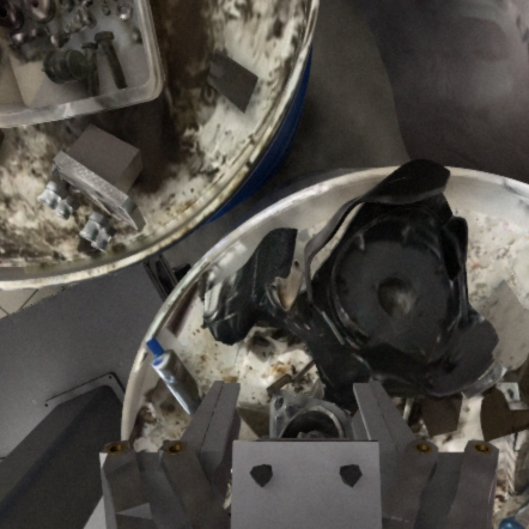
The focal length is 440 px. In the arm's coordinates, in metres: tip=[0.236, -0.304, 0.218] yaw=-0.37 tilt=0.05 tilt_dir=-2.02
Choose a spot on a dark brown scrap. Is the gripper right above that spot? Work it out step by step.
Dark brown scrap: pixel (497, 414)
Spot straight below the gripper: (294, 300)
Gap right in the picture ≈ 0.215 m
Gap up in the picture ≈ -0.142 m
Picture right, in the arm's axes = (cos(yaw), sin(yaw)) = (cos(-0.37), sin(-0.37)) = (0.932, -0.362)
Picture up, in the arm's axes = (-sin(yaw), cos(yaw)) = (0.362, 0.932)
Move = gap right * picture right + gap up * picture up = 0.215 * (0.932, -0.362) + (-0.142) * (0.362, 0.932) = (0.149, -0.210) m
Goal = tip + move = (0.236, -0.304) + (0.149, -0.210) = (0.385, -0.514) m
Length of the move = sqrt(0.149^2 + (-0.210)^2) = 0.257 m
Lined up (within 0.02 m)? 0.257 >= 0.02, so no
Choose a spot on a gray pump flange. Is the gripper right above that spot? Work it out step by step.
Gray pump flange: pixel (114, 165)
Spot straight below the gripper: (294, 300)
Gap right in the picture ≈ -0.146 m
Gap up in the picture ≈ 0.110 m
Picture right, in the arm's axes = (cos(yaw), sin(yaw)) = (cos(-0.37), sin(-0.37)) = (0.932, -0.362)
Picture up, in the arm's axes = (-sin(yaw), cos(yaw)) = (0.362, 0.932)
Move = gap right * picture right + gap up * picture up = -0.146 * (0.932, -0.362) + 0.110 * (0.362, 0.932) = (-0.096, 0.155) m
Goal = tip + move = (0.236, -0.304) + (-0.096, 0.155) = (0.140, -0.149) m
Length of the move = sqrt((-0.096)^2 + 0.155^2) = 0.182 m
Lined up (within 0.02 m)? 0.182 >= 0.02, so no
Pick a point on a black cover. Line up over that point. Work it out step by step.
Black cover: pixel (378, 271)
Spot straight below the gripper: (294, 300)
Gap right in the picture ≈ 0.069 m
Gap up in the picture ≈ 0.028 m
Picture right, in the arm's axes = (cos(yaw), sin(yaw)) = (cos(-0.37), sin(-0.37)) = (0.932, -0.362)
Picture up, in the arm's axes = (-sin(yaw), cos(yaw)) = (0.362, 0.932)
Move = gap right * picture right + gap up * picture up = 0.069 * (0.932, -0.362) + 0.028 * (0.362, 0.932) = (0.074, 0.001) m
Goal = tip + move = (0.236, -0.304) + (0.074, 0.001) = (0.310, -0.303) m
Length of the move = sqrt(0.074^2 + 0.001^2) = 0.074 m
Already lined up (within 0.02 m)? 0.074 >= 0.02, so no
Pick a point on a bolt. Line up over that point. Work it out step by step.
Bolt: pixel (95, 87)
Spot straight below the gripper: (294, 300)
Gap right in the picture ≈ -0.171 m
Gap up in the picture ≈ 0.174 m
Picture right, in the arm's axes = (cos(yaw), sin(yaw)) = (cos(-0.37), sin(-0.37)) = (0.932, -0.362)
Picture up, in the arm's axes = (-sin(yaw), cos(yaw)) = (0.362, 0.932)
Move = gap right * picture right + gap up * picture up = -0.171 * (0.932, -0.362) + 0.174 * (0.362, 0.932) = (-0.096, 0.224) m
Goal = tip + move = (0.236, -0.304) + (-0.096, 0.224) = (0.140, -0.080) m
Length of the move = sqrt((-0.096)^2 + 0.224^2) = 0.244 m
Already lined up (within 0.02 m)? 0.244 >= 0.02, so no
